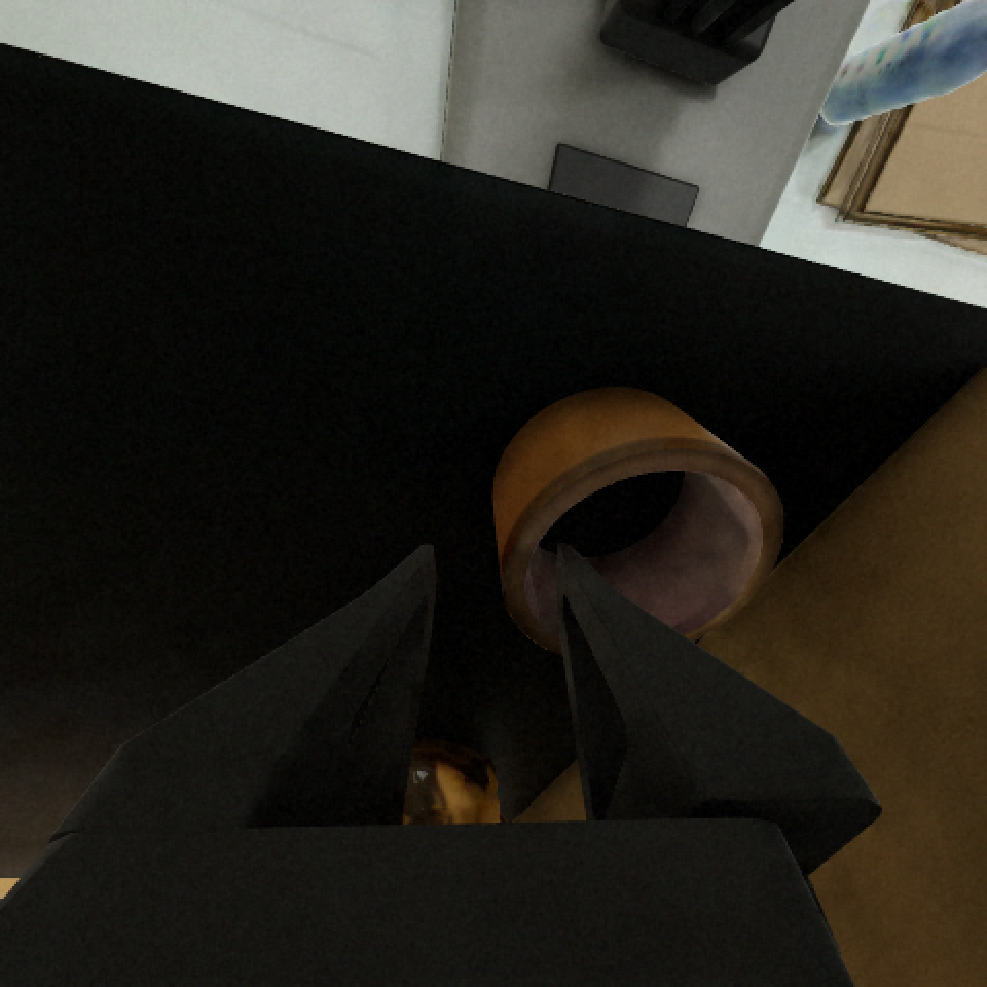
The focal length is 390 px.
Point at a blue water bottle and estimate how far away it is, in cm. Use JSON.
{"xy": [955, 44], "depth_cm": 46.6}
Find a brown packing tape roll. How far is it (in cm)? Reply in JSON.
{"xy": [728, 552], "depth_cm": 13.0}
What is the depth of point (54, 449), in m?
0.126
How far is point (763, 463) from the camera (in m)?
0.157
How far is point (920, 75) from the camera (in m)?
0.502
